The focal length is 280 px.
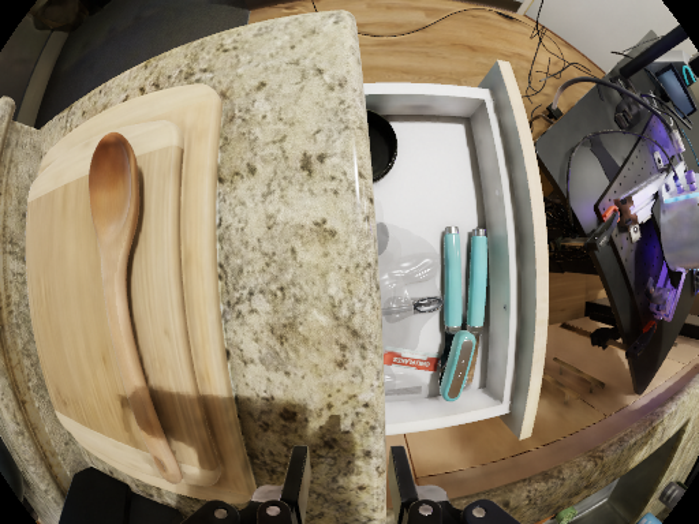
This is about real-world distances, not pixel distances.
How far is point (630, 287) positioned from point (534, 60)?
1.414 meters

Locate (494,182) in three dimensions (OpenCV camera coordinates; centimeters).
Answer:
(17.2, -9.5, 29.3)

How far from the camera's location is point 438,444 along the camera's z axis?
40.4cm

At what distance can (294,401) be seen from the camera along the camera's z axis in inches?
8.44

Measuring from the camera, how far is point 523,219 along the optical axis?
0.266 m

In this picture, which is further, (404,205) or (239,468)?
(404,205)

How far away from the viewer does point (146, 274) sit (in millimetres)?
181

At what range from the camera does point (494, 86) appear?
0.876 feet

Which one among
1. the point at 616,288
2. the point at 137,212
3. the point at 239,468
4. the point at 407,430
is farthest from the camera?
the point at 616,288

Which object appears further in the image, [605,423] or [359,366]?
[605,423]

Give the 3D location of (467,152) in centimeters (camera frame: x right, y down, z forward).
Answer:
(15.6, -14.5, 32.9)

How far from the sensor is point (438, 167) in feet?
1.082

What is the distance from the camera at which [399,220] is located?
0.332m

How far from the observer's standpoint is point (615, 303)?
0.320 metres

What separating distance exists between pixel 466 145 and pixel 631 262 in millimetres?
359

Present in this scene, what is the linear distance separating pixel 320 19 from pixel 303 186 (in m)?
0.183

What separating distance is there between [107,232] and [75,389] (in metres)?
0.210
